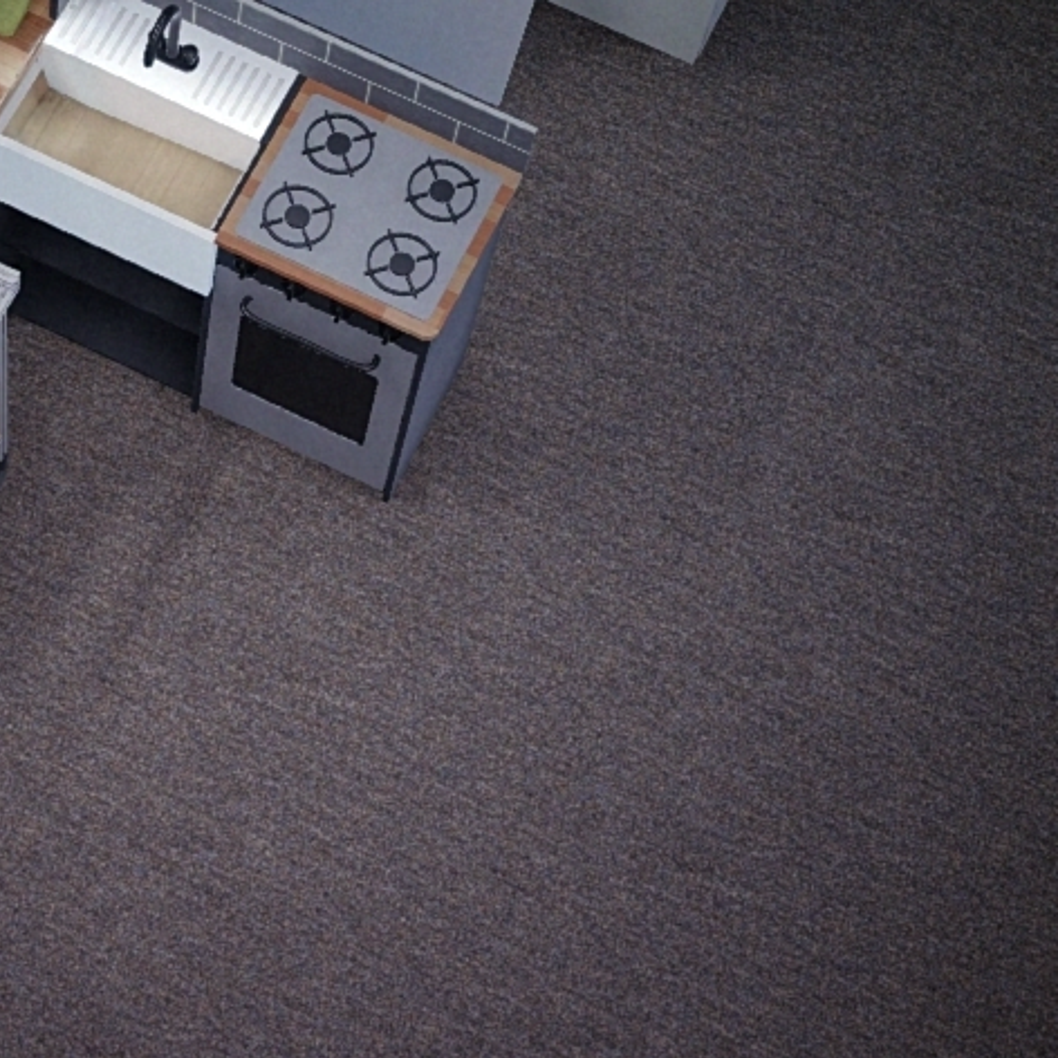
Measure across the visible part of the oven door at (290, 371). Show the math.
True size ≈ 29.3 cm
Endpoints: (208, 334), (401, 423)
Size in the image = √((401 − 208)² + (423 − 334)²) = 213 px
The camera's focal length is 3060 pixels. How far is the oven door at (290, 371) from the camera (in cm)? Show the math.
Distance from the camera = focal length × true size / size in the image = 3060 × 29.3 / 213 = 420.9 cm
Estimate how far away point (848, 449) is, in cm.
447.5
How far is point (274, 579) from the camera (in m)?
4.337
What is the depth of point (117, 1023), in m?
4.056
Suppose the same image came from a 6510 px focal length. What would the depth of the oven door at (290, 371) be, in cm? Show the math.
Distance from the camera = focal length × true size / size in the image = 6510 × 29.3 / 213 = 895.5 cm
